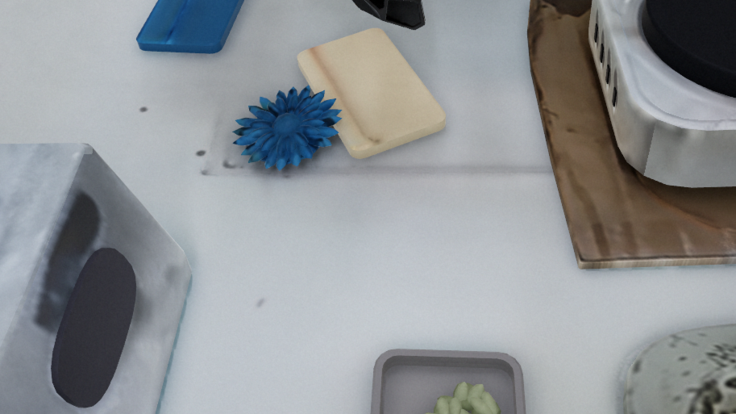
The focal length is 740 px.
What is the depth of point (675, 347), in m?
0.289
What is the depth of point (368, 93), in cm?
40.4
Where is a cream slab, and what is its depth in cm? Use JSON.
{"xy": [380, 104], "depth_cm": 39.7}
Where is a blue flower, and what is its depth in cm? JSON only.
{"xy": [295, 115], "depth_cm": 38.9}
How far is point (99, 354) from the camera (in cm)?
26.6
